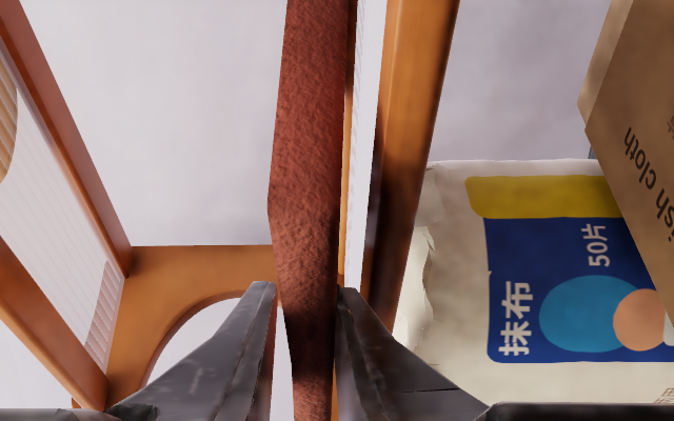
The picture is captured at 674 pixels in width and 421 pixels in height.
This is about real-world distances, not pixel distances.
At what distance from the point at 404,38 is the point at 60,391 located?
519 mm

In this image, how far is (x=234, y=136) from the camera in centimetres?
41.6

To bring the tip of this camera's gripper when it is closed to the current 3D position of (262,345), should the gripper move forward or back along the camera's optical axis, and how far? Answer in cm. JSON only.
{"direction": "back", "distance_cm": 4.0}

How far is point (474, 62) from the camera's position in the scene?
1.301 feet

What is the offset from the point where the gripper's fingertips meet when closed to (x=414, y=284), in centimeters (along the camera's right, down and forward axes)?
(3.4, 1.1, 8.2)

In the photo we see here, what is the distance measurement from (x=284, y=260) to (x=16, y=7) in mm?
199

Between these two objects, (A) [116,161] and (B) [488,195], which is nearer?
(B) [488,195]

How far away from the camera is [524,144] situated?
1.390 feet

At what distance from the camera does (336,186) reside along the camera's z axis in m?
0.102

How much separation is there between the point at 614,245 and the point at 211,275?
0.800ft

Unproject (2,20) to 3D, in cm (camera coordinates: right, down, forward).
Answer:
(-12.3, -7.0, 23.5)

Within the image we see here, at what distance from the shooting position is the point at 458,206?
22.4 cm

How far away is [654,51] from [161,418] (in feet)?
0.583

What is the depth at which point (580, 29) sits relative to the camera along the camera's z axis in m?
0.388

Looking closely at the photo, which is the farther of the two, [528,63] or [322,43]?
[528,63]

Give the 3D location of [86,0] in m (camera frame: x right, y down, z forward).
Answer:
(-0.147, -0.123, 0.373)

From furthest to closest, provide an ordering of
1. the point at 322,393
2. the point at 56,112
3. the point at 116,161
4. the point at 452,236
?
the point at 116,161
the point at 56,112
the point at 452,236
the point at 322,393

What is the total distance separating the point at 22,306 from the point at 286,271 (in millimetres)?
182

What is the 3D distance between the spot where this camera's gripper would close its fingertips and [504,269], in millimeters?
97

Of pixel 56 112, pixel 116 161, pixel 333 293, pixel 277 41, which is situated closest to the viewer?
pixel 333 293

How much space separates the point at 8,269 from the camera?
9.36 inches

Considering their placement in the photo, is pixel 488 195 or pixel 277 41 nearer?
pixel 488 195

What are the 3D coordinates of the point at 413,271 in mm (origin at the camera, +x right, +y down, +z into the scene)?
(27, 22, 228)

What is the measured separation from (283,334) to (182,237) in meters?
0.112

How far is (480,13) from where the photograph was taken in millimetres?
382

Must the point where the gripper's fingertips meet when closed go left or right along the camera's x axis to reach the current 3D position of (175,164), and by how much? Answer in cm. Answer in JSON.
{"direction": "left", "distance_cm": 10.2}

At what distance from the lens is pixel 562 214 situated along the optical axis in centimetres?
22.4
